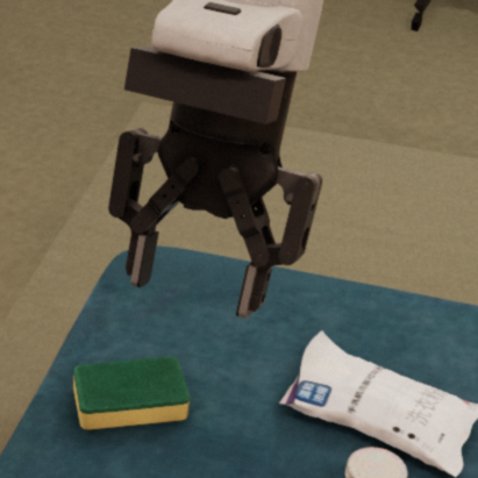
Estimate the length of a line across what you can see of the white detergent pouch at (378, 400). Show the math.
Actual size ~ 17.8 cm
Opposite edges: (300, 366), (467, 439)
Size in pixels = sqrt((467 - 300)**2 + (439 - 366)**2) = 182 px
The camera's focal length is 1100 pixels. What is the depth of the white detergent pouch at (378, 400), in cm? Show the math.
Depth = focal length * actual size / size in pixels = 1100 * 17.8 / 182 = 107.6 cm
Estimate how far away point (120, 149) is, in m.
0.74
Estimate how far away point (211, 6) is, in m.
0.64
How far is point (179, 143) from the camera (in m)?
0.73
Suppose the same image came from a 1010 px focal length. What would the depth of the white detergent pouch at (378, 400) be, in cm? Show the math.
Depth = focal length * actual size / size in pixels = 1010 * 17.8 / 182 = 98.8 cm
